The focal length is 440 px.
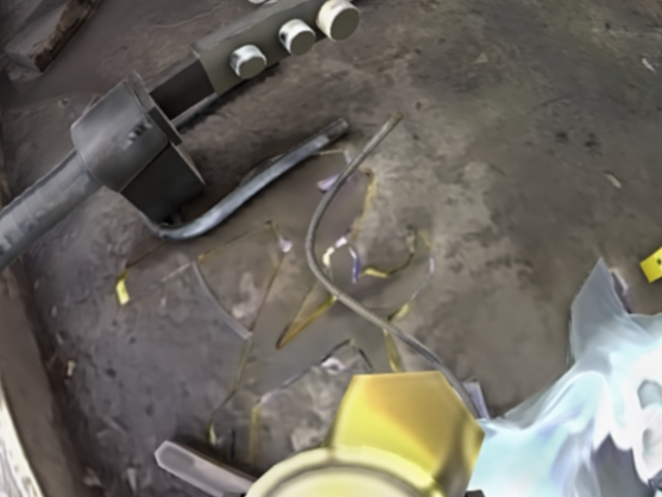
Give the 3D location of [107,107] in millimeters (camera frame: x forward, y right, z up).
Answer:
(244, -142, 88)

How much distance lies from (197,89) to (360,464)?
0.265m

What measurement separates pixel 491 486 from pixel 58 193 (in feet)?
1.010

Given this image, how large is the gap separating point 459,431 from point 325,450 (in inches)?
1.42

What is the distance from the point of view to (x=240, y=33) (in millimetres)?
262

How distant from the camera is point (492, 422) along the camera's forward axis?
0.227m

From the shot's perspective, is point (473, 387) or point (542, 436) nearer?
point (542, 436)

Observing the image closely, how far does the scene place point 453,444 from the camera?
10.6 cm

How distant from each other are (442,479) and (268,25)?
281 mm

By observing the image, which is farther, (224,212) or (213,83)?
(224,212)

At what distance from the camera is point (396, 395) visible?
112 millimetres

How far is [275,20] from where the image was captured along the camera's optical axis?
0.890 ft

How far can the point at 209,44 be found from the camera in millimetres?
257

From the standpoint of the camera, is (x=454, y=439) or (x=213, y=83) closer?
(x=454, y=439)

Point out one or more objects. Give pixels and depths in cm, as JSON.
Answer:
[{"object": "grey pipe welding heater", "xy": [115, 129], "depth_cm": 24.0}, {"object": "thin bent tube", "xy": [418, 345], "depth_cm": 26.5}]

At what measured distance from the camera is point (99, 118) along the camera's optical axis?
9.53 inches

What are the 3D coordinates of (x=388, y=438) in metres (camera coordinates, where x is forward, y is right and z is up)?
(0.109, 0.015, -0.050)

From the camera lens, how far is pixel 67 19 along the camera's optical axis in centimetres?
45.7
